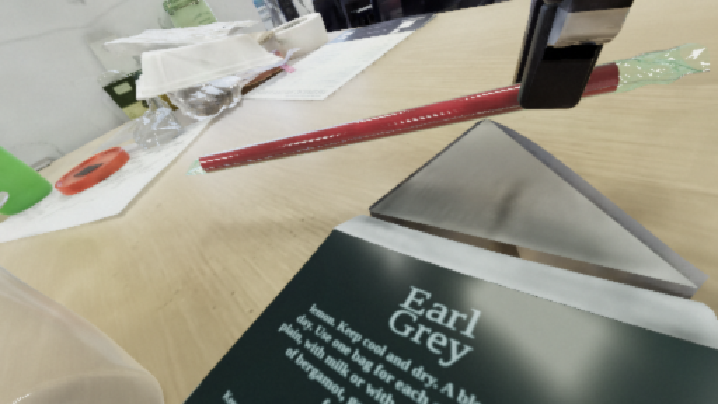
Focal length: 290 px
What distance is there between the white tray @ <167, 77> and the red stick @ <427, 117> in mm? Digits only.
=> 450
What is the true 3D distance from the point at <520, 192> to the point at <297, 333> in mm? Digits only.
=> 60
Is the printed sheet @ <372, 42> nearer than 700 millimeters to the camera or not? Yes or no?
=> Yes.
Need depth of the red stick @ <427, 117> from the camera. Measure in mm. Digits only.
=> 137
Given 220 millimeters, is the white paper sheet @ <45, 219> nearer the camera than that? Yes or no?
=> No.
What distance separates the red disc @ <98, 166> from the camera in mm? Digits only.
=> 403
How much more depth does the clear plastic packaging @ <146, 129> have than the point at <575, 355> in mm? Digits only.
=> 388
